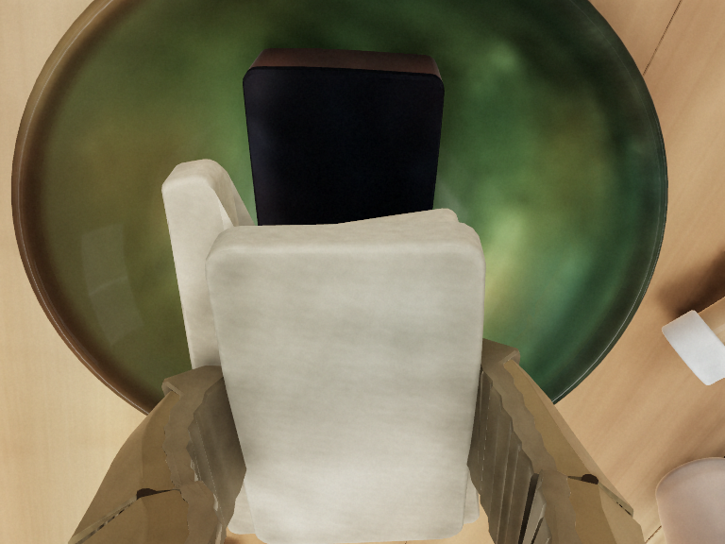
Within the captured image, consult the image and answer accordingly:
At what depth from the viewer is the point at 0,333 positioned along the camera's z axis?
269 millimetres

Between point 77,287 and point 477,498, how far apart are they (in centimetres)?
15.2

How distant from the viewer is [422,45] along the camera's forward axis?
0.587ft

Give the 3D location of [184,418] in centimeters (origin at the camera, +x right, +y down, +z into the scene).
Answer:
(-3.5, 2.8, 10.8)

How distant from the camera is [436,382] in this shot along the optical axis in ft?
0.400

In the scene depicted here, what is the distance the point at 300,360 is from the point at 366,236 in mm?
31

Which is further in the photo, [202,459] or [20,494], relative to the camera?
[20,494]

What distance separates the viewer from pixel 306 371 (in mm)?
120

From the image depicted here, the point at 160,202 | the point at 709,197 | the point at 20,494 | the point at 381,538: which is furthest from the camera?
the point at 20,494

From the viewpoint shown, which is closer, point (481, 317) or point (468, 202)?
point (481, 317)

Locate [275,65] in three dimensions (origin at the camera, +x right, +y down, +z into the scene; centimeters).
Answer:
(-2.5, -5.9, 15.8)

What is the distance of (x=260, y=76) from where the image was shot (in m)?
0.155

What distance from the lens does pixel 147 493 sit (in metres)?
0.090

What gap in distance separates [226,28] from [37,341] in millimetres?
190

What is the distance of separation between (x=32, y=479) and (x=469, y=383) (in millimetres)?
316

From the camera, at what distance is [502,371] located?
4.74 inches

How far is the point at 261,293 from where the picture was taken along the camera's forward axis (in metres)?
0.109
